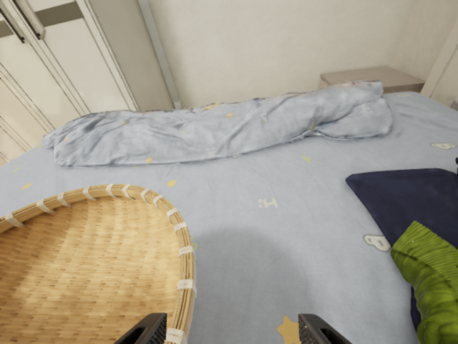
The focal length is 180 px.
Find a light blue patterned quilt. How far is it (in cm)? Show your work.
Position in the image: (212, 135)
Endpoints: (54, 148), (390, 107)
Size in pixels = √((390 - 54)² + (148 - 107)²) = 338 px
Physical size ≈ 138.4 cm
Depth = focal length × physical size / size in pixels = 180 × 138.4 / 338 = 73.7 cm
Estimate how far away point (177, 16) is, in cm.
121.7
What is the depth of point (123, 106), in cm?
116.1
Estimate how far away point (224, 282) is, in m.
0.331
